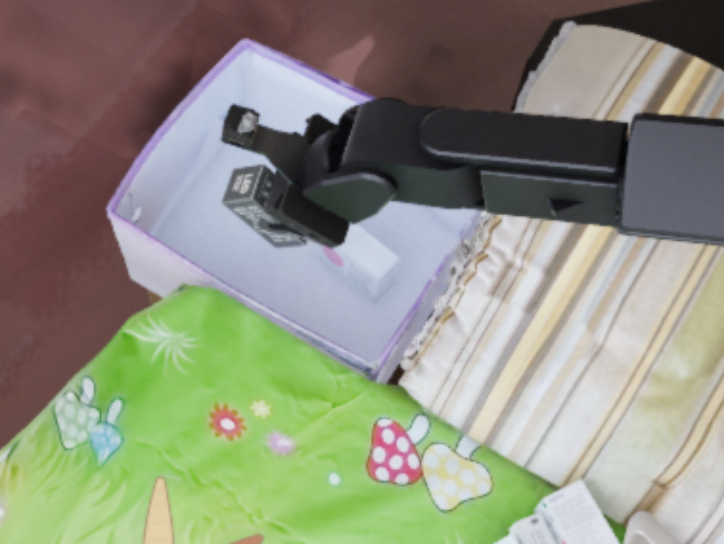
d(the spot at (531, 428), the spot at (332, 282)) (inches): 12.7
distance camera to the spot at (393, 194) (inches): 35.4
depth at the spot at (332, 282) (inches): 48.4
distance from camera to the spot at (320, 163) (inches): 36.4
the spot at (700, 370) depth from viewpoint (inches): 38.0
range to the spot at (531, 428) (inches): 38.9
